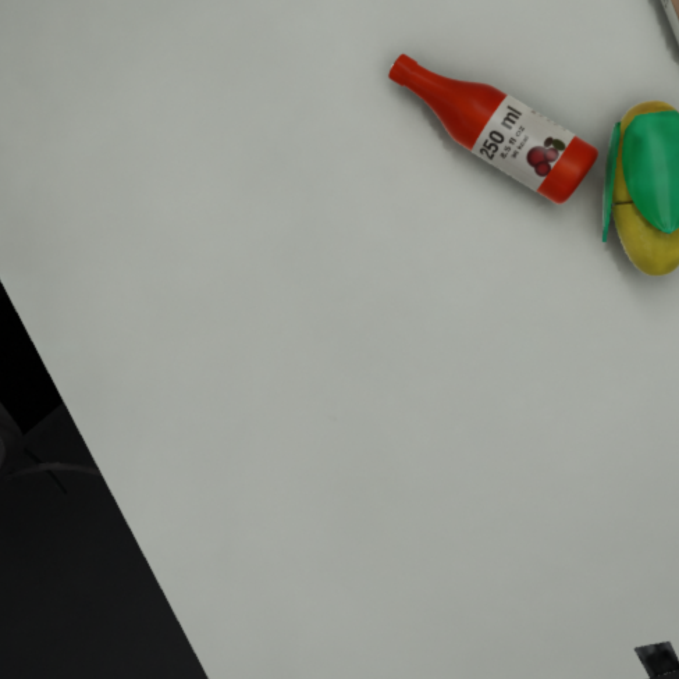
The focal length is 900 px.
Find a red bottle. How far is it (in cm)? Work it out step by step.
Location: (544, 149)
Edges: (392, 65), (582, 179)
Apparent size = √((582 - 392)² + (179 - 65)²) = 222 px
Real size ≈ 11.0 cm
Distance from the camera = focal length × real size / apparent size = 900 × 11.0 / 222 = 44.6 cm
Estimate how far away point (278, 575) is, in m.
0.541
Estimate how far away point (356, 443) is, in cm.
51.4
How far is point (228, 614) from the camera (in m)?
0.556
